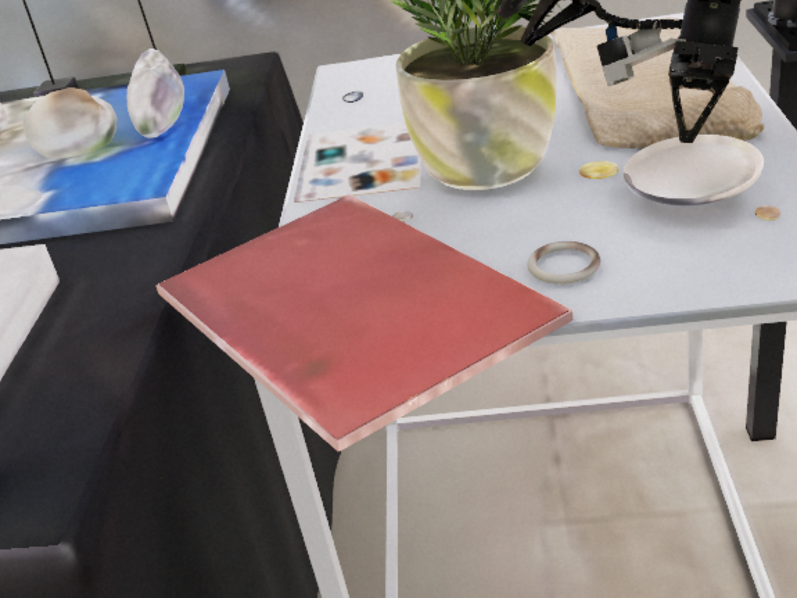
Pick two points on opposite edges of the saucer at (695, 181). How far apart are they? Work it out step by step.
Real size ≈ 14.1 cm
Edge pixels: (623, 178), (763, 163)
Size in pixels = sqrt((763 - 623)^2 + (178 - 163)^2) = 141 px
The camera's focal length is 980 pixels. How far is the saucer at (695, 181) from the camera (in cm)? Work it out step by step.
Depth = focal length * real size / size in pixels = 980 * 14.1 / 141 = 98.0 cm
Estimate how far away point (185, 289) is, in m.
1.04
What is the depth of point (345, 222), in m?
1.11
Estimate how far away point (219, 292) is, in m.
1.02
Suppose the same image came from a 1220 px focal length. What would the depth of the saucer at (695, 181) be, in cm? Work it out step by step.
Depth = focal length * real size / size in pixels = 1220 * 14.1 / 141 = 122.0 cm
